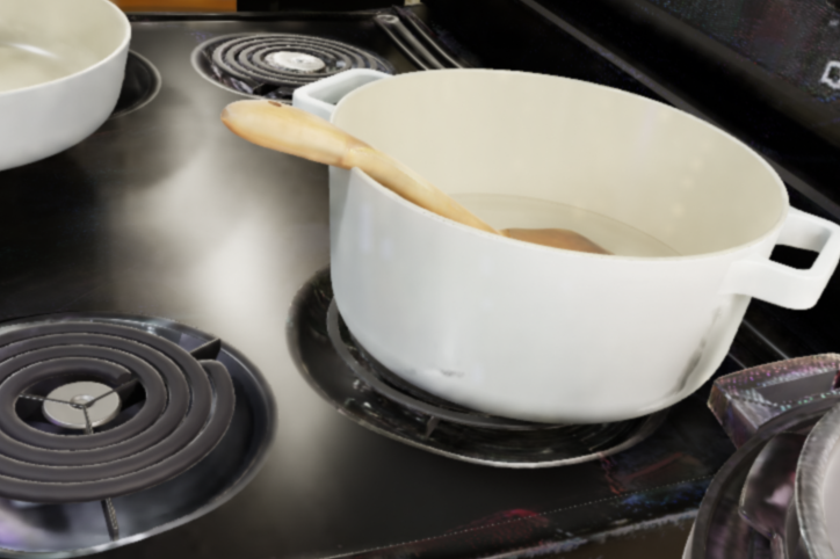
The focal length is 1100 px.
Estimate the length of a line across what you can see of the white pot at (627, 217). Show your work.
Actual span ≈ 24.3 cm
Opposite edges: (329, 224), (828, 280)
Span in the image = √((828 - 329)² + (280 - 224)²) = 502 px
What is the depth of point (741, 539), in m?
0.324
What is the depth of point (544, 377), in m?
0.522
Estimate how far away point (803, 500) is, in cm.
29.4
